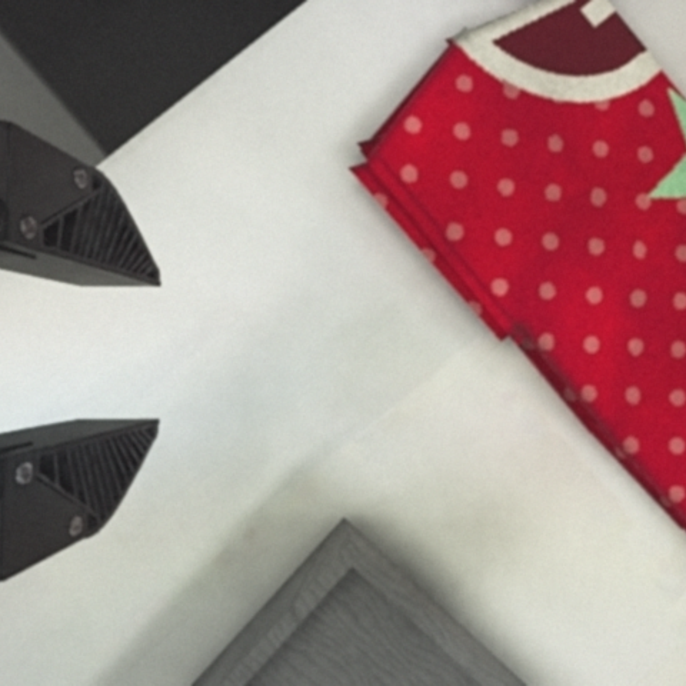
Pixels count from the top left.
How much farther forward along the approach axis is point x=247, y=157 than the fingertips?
13.0 cm
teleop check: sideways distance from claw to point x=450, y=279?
10.5 cm to the right
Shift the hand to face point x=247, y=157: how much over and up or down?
0.0 cm to the right, 10.4 cm up
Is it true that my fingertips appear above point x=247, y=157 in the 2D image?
no
